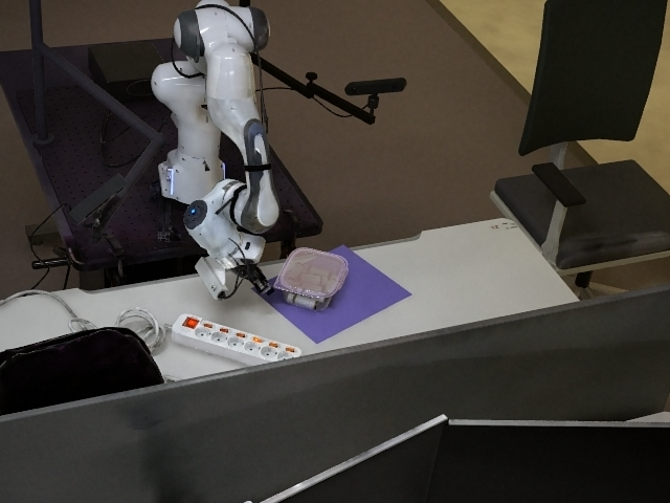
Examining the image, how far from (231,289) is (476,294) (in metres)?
0.644

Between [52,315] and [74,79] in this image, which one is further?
[74,79]

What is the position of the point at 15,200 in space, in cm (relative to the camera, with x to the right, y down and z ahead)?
(-120.8, -19.2, 436.1)

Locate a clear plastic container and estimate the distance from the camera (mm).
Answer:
(310, 281), 2907 mm

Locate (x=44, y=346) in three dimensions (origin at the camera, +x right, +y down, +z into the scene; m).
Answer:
(-0.531, 0.173, 2.111)

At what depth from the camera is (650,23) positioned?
149.38 inches

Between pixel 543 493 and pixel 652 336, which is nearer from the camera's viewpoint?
pixel 543 493

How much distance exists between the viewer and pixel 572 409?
2620mm

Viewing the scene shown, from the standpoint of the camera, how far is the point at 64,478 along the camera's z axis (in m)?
2.129

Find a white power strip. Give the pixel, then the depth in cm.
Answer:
[266, 350], 275.2 cm

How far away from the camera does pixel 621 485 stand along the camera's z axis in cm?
211.0

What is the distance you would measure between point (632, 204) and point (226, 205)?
175.5 cm

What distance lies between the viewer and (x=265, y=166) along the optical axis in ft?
8.539

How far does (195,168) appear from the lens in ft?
9.949

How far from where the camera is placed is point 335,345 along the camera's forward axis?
111.40 inches

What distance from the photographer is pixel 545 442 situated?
2.024m

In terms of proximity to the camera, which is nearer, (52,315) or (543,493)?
(543,493)

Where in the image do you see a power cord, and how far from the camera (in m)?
[155,342], 2.704 m

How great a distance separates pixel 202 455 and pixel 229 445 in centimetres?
5.6

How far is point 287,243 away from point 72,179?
2.048 feet
